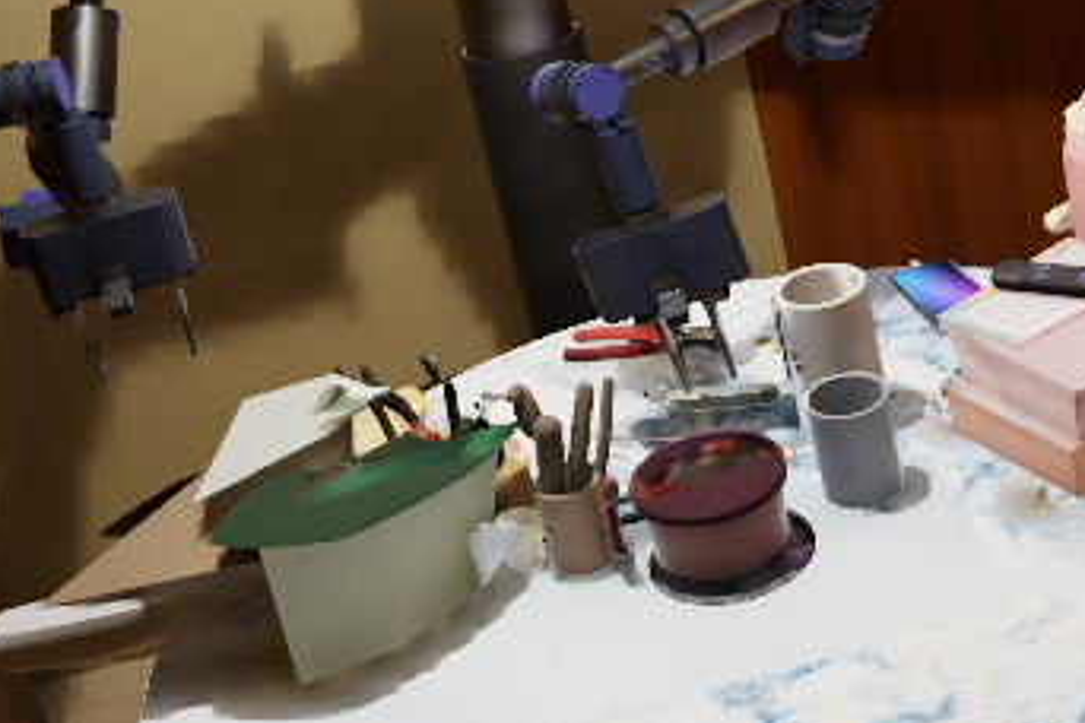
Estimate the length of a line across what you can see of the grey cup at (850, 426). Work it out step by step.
True span ≈ 12.7 cm
Edges: (841, 374), (865, 506)
Span in the image = √((865 − 841)² + (506 − 374)²) = 134 px
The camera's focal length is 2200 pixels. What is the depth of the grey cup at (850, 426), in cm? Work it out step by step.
Depth = focal length × true span ÷ span in the image = 2200 × 12.7 ÷ 134 = 208.5 cm
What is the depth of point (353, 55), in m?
3.153
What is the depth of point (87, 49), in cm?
249.8
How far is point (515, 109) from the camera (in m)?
2.682
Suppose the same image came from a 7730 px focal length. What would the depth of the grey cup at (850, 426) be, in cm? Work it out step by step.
Depth = focal length × true span ÷ span in the image = 7730 × 12.7 ÷ 134 = 732.6 cm
